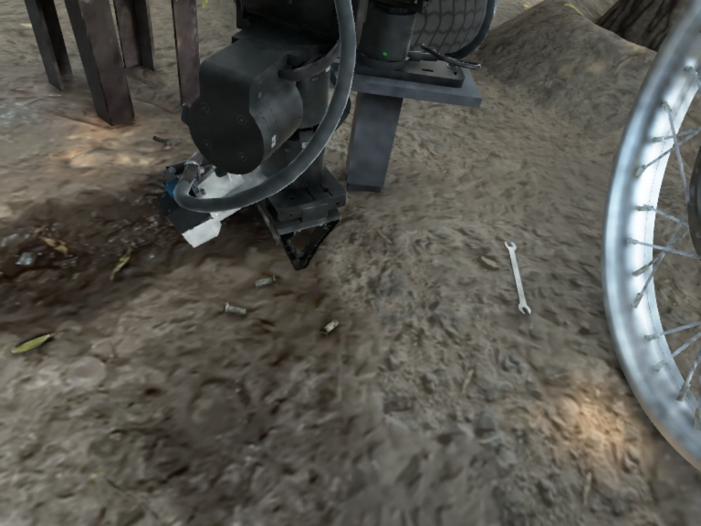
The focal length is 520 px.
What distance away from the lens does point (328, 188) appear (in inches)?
17.61

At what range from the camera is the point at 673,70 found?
0.57 meters

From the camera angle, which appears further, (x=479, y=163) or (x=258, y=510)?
(x=479, y=163)

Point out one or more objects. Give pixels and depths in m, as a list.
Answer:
- rusty metal stand (107, 63): 0.671 m
- silver wrench (517, 277): 0.622 m

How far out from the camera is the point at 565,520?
1.361ft

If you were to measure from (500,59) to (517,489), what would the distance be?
3.076ft

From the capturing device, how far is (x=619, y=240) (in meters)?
0.61

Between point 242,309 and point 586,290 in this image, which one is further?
point 586,290

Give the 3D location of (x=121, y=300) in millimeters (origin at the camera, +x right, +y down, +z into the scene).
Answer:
(-226, 38, 515)

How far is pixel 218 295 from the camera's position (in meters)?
0.54

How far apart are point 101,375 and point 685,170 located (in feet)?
3.11

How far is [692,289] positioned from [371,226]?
1.355 feet

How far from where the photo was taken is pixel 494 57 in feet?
3.67

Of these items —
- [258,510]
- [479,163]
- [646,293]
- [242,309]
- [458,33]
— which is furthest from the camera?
[458,33]

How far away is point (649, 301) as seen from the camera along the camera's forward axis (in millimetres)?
591

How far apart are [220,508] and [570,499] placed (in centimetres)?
28.1

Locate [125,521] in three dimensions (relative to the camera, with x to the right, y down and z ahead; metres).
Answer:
(-0.163, 0.187, 0.377)

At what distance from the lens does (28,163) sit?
2.140ft
